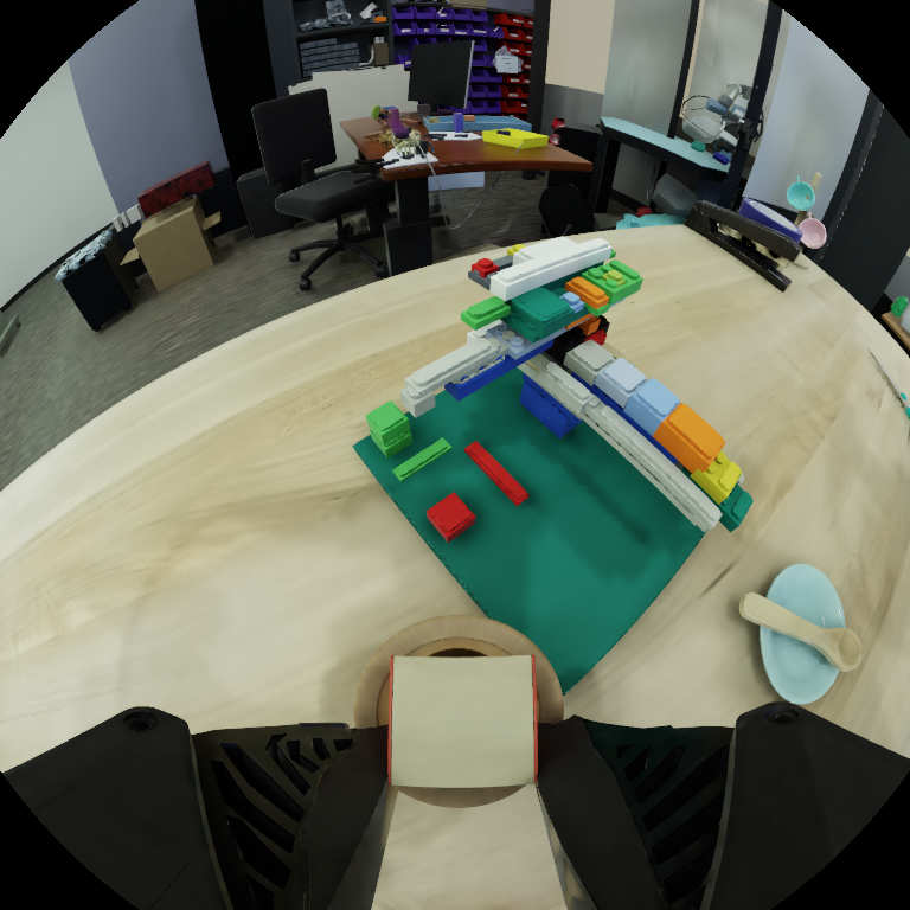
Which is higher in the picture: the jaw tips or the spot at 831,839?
The jaw tips are higher in the picture.
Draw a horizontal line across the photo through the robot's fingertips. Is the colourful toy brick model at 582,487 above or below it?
The colourful toy brick model at 582,487 appears above the robot's fingertips in the photo.
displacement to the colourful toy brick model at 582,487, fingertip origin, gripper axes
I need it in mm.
To get to the colourful toy brick model at 582,487: 62 millimetres to the right, 64 millimetres up and 96 millimetres forward.
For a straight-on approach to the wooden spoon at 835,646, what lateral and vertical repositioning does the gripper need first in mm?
Shift 204 millimetres to the right and 31 millimetres down.
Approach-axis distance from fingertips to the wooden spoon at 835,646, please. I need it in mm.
37 millimetres.
